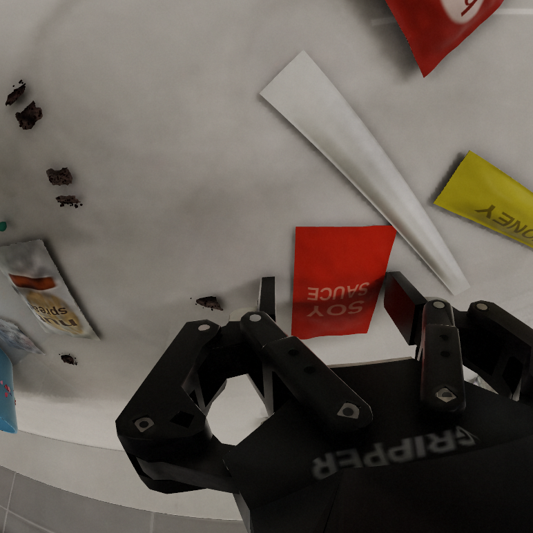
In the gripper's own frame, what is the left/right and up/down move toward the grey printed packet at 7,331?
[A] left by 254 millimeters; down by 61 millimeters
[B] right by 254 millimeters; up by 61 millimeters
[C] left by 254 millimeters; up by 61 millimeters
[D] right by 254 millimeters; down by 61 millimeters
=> A
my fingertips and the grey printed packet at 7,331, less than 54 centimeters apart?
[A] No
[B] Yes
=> B
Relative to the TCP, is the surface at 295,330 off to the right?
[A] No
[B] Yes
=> A
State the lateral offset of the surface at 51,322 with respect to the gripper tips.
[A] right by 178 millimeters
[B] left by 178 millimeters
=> B
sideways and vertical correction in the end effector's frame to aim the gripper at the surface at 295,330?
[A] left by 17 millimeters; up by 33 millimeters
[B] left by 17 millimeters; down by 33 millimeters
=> B
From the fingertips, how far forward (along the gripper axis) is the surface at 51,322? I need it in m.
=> 0.005 meters
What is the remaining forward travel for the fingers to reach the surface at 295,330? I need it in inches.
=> 0.4 inches
